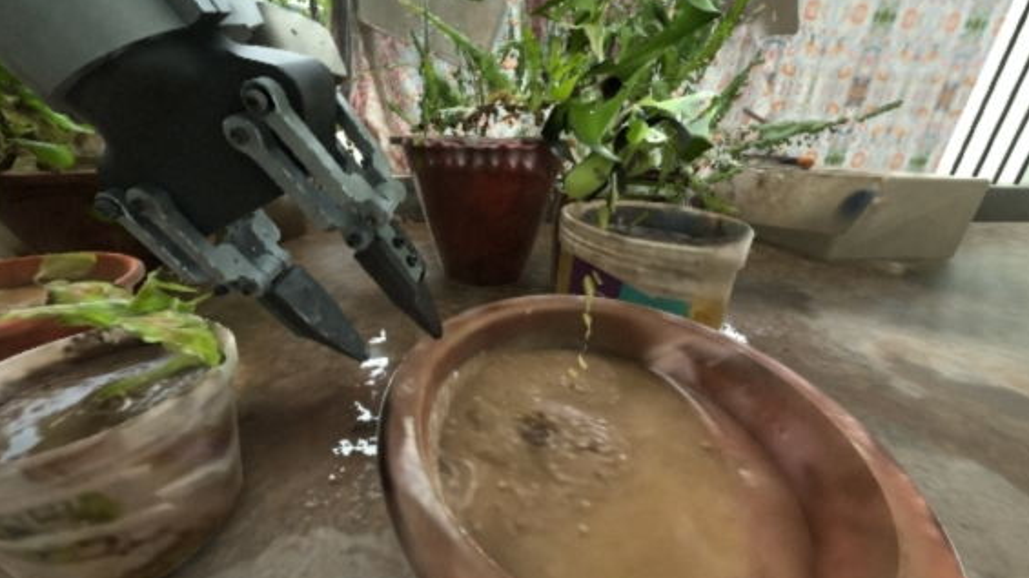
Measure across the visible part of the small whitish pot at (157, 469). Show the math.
True size ≈ 17.2 cm
Edge pixels: (16, 355), (212, 533)
Size in the image = √((212 − 16)² + (533 − 355)²) = 265 px
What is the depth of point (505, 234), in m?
0.584
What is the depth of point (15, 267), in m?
0.350
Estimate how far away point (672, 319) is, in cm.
23.8
